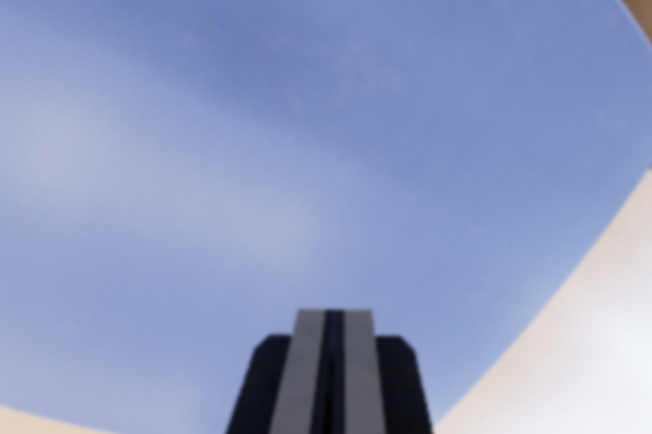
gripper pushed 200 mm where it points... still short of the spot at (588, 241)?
no

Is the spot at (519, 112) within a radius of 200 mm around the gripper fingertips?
yes

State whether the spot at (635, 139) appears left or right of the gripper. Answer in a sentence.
To reach the spot at (635, 139), the hand has to go right.

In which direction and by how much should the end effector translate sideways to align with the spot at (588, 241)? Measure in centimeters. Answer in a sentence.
The TCP must translate sideways to align with the spot at (588, 241), by 10.8 cm to the right.

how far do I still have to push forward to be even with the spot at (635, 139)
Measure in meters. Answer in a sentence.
Only counting the approach direction, the spot at (635, 139) is forward of the fingertip plane by 0.109 m.

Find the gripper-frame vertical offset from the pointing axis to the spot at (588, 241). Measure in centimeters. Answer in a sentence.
For the arm to point straight at the spot at (588, 241), its up/down shift in the tool frame is 2.4 cm down.

